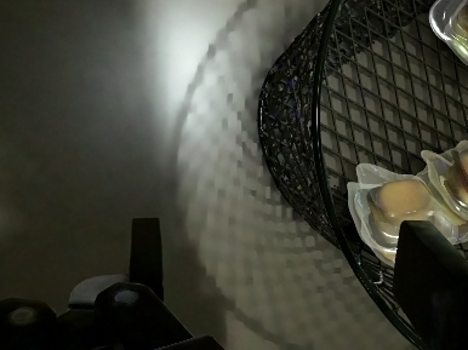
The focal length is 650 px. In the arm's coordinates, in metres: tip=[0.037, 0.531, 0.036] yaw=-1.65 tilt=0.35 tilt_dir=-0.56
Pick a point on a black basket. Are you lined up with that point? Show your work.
Black basket: at (329, 15)
Spot straight below the gripper: (176, 207)
Gap right in the image ≈ 0.023 m
Gap up in the image ≈ 0.067 m
Image right, in the arm's axes = (cos(yaw), sin(yaw)) = (cos(-1.65), sin(-1.65)) = (-0.079, -0.997)
Image up, in the arm's axes = (-sin(yaw), cos(yaw)) = (0.997, -0.079)
Move = gap right × image right + gap up × image up = 0.023 × (-0.079, -0.997) + 0.067 × (0.997, -0.079) = (0.065, -0.028) m
Target = tip + move = (0.037, 0.531) + (0.065, -0.028) = (0.102, 0.503) m
Length of the move = √(0.065² + (-0.028)²) = 0.071 m
Lined up (within 0.02 m)? 0.071 ≥ 0.02, so no
